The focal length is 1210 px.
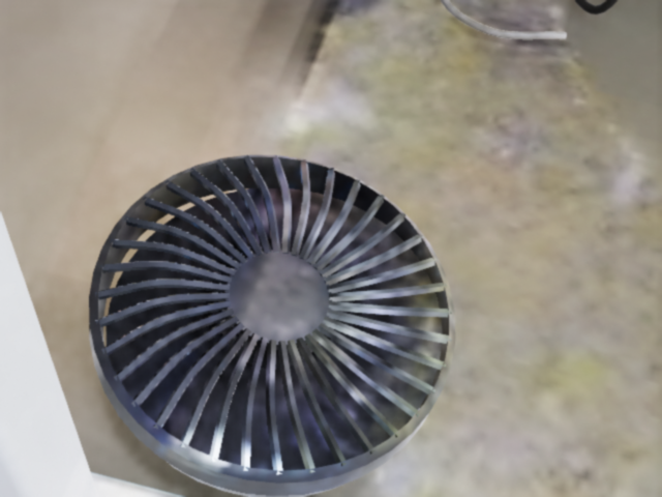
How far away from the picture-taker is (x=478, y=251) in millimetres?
797

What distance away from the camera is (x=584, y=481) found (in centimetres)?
71.0

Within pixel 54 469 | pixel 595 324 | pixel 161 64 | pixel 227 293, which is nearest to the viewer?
pixel 54 469

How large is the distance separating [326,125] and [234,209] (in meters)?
0.177

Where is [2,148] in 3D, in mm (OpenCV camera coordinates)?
(-226, -69, 831)

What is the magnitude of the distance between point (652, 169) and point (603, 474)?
0.770 feet

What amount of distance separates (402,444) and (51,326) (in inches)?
9.49

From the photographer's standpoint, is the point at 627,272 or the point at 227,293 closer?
the point at 227,293

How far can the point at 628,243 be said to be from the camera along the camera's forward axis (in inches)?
31.65

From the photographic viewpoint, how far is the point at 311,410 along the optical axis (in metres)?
0.641

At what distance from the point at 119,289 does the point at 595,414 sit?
0.972 feet

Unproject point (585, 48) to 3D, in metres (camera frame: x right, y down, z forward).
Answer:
(0.190, -0.149, 0.899)

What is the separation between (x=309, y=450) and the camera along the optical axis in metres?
0.634

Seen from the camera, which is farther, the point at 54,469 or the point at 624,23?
the point at 624,23

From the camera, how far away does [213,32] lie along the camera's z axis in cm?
89.6

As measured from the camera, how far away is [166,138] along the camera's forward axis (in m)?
0.840

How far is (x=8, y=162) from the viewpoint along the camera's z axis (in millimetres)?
825
